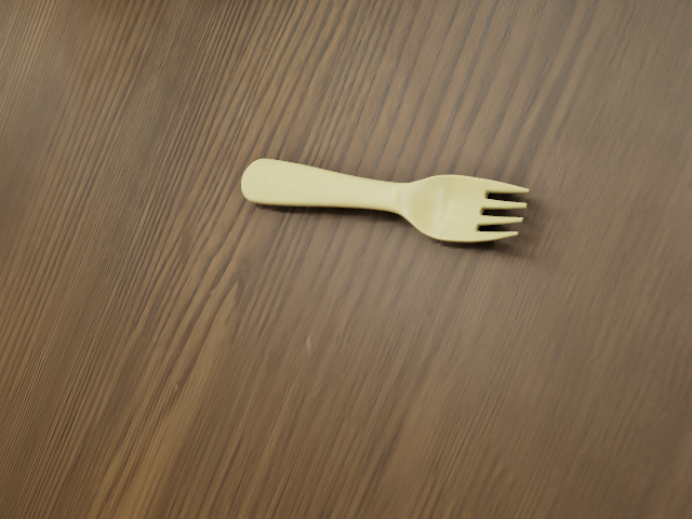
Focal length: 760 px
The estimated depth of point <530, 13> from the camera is 28.7 cm.
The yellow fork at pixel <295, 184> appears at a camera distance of 33.5 cm.
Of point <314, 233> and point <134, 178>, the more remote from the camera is point <134, 178>.
